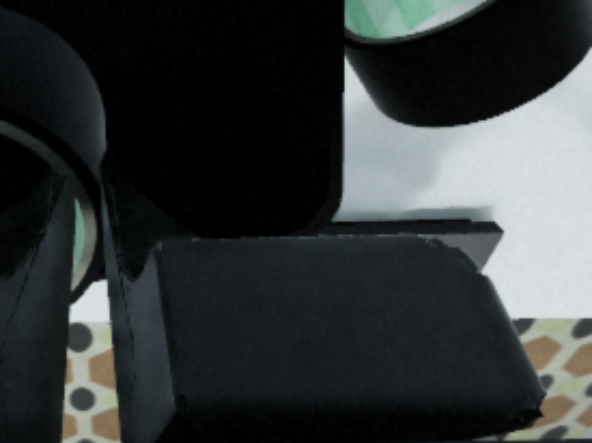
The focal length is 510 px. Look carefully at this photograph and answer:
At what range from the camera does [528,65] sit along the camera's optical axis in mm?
230

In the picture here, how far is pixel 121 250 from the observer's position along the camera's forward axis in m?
0.07

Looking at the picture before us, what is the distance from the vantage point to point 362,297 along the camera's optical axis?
0.03m

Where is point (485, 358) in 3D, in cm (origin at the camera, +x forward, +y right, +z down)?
(3.4, 0.8, 0.7)

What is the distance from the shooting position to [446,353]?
0.03 metres

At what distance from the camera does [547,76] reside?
0.779ft

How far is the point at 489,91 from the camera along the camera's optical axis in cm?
23.5

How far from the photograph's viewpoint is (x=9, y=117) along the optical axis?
0.304 feet

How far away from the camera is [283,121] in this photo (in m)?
0.23

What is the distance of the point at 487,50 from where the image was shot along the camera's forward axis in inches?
8.65
